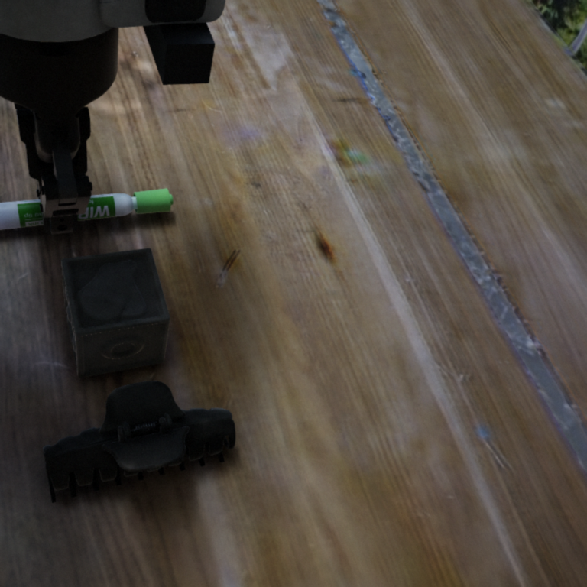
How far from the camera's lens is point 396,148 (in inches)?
24.26

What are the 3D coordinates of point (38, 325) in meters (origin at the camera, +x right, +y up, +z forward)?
(-0.162, -0.021, 0.441)

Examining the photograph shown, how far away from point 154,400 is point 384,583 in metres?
0.169

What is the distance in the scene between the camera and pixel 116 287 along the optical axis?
40.7cm

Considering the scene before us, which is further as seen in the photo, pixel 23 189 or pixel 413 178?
pixel 413 178

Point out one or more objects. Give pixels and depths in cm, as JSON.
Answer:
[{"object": "dark gray block", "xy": [101, 305], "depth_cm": 39.8}, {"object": "green cylinder", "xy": [147, 199], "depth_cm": 49.5}]

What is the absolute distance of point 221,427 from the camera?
39.3 centimetres

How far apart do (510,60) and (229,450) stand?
54.0cm

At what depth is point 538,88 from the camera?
72.1 centimetres

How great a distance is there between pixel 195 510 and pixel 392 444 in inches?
5.26

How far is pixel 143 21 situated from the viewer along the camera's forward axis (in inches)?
13.44

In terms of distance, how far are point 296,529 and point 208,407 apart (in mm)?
92

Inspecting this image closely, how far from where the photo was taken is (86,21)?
1.062 feet

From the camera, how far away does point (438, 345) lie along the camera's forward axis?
0.502 meters

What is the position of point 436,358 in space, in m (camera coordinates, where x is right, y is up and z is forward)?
(0.102, -0.046, 0.496)

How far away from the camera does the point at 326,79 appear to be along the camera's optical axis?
25.61 inches

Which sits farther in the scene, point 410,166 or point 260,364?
point 410,166

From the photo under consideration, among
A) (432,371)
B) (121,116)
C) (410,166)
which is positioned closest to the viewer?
(432,371)
